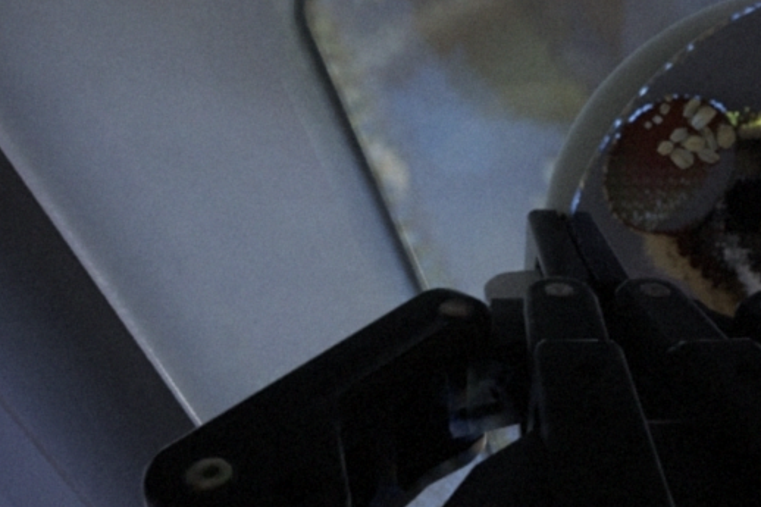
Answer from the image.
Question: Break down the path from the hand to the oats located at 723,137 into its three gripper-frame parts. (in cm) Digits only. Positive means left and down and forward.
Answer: -6.2, -0.8, 6.1

